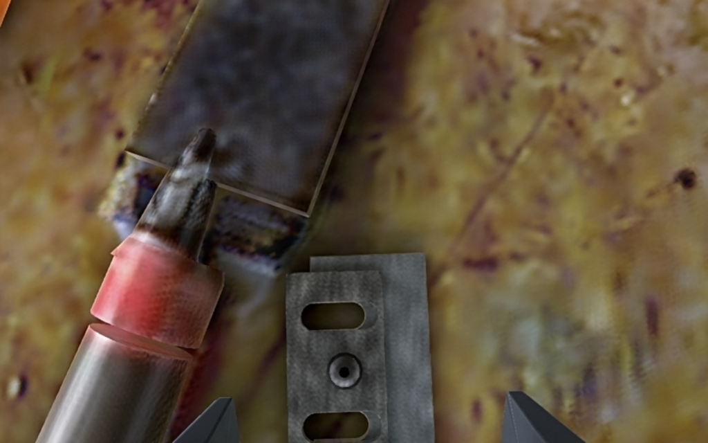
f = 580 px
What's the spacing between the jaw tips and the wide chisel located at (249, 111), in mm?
75 millimeters
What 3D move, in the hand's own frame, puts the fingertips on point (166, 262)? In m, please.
Left by 0.043 meters / up by 0.025 meters / forward by 0.019 meters
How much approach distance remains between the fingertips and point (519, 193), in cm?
5.0 centimeters
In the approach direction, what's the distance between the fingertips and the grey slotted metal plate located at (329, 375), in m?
0.021 meters
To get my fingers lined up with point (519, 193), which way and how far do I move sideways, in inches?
Right by 1.6 inches
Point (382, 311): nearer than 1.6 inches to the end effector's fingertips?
Yes
